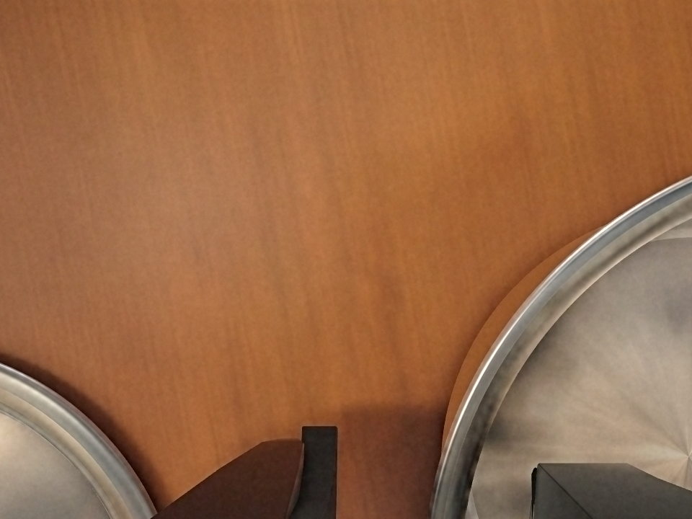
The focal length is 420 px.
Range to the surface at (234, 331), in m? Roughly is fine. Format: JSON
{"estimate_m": 0.08}
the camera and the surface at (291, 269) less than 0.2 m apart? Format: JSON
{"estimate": true}
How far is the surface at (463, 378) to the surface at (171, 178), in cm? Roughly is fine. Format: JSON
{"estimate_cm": 6}
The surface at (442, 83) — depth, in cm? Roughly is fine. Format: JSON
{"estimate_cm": 7}
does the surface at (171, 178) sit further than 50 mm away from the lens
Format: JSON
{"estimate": true}
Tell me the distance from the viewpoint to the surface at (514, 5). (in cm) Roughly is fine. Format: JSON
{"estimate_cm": 7}
